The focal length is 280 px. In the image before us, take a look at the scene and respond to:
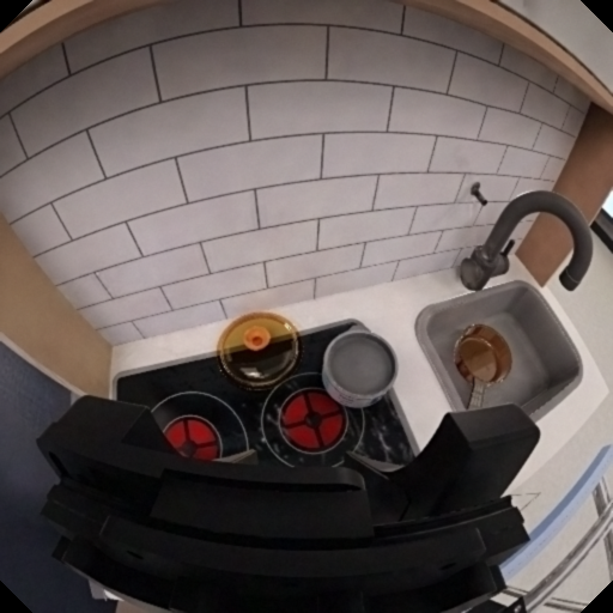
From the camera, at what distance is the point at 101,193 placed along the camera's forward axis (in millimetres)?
145

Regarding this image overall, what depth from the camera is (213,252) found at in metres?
0.221

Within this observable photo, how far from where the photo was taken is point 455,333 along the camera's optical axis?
0.360 m

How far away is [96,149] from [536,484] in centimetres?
139.1

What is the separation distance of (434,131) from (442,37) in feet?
0.259

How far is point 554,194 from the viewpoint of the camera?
17.6 centimetres

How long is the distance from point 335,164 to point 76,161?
181mm

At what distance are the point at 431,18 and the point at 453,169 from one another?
140 mm

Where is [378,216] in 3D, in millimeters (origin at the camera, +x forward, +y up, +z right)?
(242, 82, 66)

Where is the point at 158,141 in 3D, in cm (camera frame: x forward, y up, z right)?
(13.6, 10.0, -9.0)

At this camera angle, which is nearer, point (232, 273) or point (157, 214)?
point (157, 214)

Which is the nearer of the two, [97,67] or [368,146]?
[97,67]

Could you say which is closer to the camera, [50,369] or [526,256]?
[50,369]

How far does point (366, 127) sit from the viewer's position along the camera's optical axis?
0.168 m

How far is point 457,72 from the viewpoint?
0.449 feet

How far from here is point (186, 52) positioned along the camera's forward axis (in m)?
0.098

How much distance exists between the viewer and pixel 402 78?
140 millimetres
